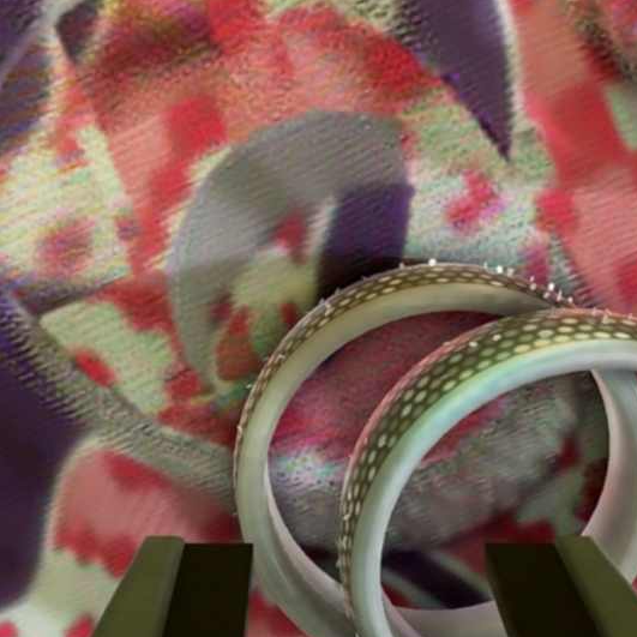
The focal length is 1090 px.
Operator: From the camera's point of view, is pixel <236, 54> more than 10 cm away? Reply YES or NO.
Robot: YES
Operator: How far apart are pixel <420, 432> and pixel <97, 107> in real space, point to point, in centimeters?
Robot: That's roughly 7.1 cm.
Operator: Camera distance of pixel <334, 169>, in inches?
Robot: It's 6.7 in away.
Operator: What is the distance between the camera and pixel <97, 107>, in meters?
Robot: Looks like 0.167 m.
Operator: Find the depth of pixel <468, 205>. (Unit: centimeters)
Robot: Roughly 17.2 cm from the viewpoint.
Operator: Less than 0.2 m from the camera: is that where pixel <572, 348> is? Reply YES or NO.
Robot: YES
